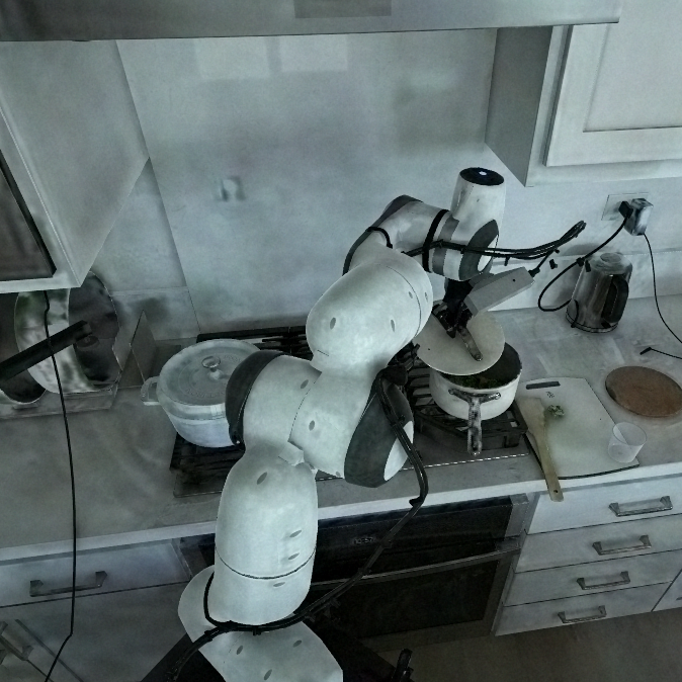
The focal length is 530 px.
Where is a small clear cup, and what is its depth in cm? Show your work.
Pixel: (625, 436)
Edge pixels: (612, 458), (636, 424)
Span in the image = sqrt((636 - 612)^2 + (458 - 424)^2) = 42 px
Actual span ≈ 8.7 cm
Distance = focal length * actual span / span in the image = 530 * 8.7 / 42 = 109.8 cm
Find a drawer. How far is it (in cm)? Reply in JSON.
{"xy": [581, 577], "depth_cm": 149.1}
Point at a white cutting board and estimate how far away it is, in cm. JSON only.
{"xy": [586, 442], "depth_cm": 118.0}
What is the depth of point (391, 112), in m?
1.179
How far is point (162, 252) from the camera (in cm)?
133.8
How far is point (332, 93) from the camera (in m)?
1.136
